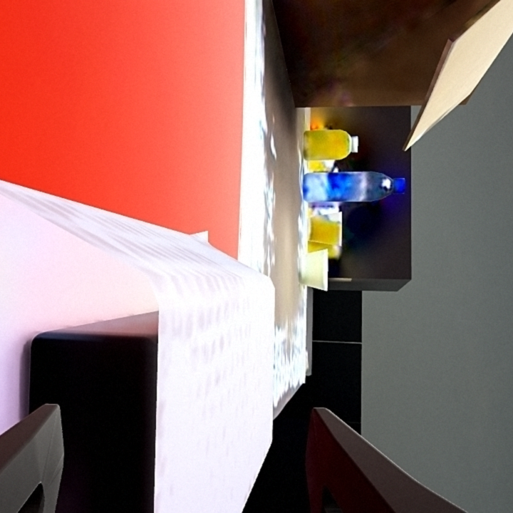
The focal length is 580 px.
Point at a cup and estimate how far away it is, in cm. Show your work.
Pixel: (314, 274)
Opposite edges: (313, 252), (313, 287)
Size in pixels = 287 − 252 = 35 px
Actual size ≈ 6.7 cm
Depth = focal length × actual size / size in pixels = 580 × 6.7 / 35 = 111.0 cm
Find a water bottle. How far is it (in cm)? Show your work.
Pixel: (315, 190)
Opposite edges: (302, 187), (404, 186)
Size in pixels = √((404 − 302)² + (187 − 186)²) = 102 px
Actual size ≈ 20.4 cm
Depth = focal length × actual size / size in pixels = 580 × 20.4 / 102 = 116.0 cm
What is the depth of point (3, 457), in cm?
8.4
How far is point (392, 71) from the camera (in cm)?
82.1
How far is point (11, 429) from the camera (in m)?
0.10
